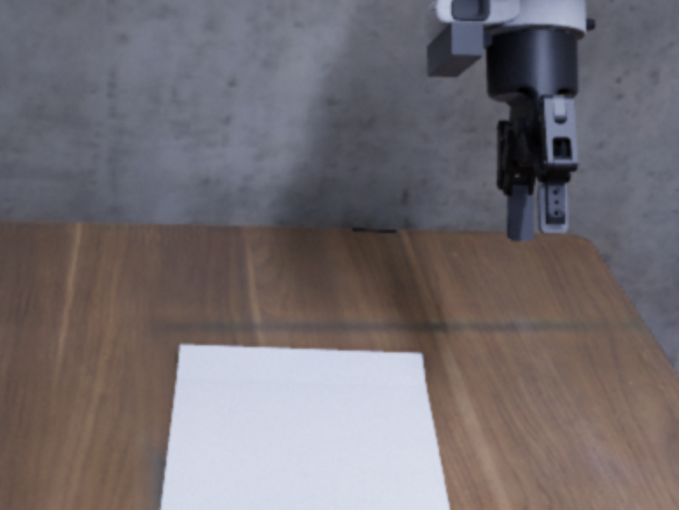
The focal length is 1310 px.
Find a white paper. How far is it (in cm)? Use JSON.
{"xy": [300, 428], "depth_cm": 108.8}
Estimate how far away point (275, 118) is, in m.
1.387
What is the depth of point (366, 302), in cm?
130.7
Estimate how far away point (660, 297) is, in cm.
158.9
